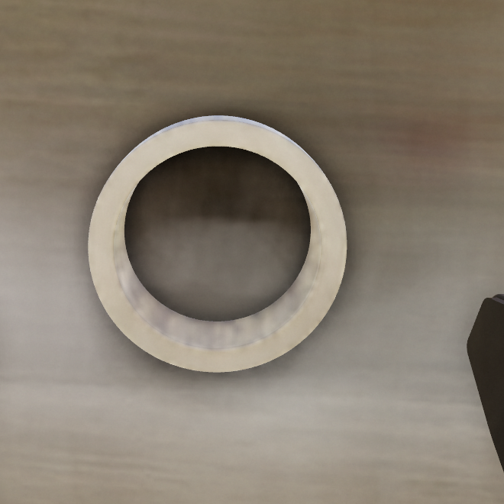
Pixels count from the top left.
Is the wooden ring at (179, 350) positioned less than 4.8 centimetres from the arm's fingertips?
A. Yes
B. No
A
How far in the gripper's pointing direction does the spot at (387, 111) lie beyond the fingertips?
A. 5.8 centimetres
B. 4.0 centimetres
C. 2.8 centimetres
B
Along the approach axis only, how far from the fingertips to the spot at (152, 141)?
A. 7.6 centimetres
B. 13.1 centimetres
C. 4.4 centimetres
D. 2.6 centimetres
D
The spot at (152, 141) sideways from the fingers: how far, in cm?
1.2 centimetres left
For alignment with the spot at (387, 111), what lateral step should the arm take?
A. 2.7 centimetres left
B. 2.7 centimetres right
B
